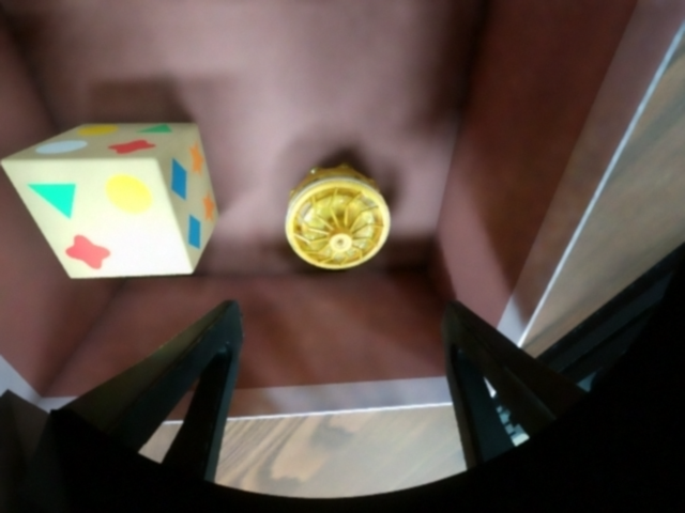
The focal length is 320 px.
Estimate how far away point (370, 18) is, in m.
0.131
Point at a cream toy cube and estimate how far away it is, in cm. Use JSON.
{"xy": [145, 203], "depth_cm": 11.7}
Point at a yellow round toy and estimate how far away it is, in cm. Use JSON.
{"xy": [332, 227], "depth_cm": 15.0}
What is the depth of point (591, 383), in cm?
23.9
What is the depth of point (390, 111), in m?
0.152
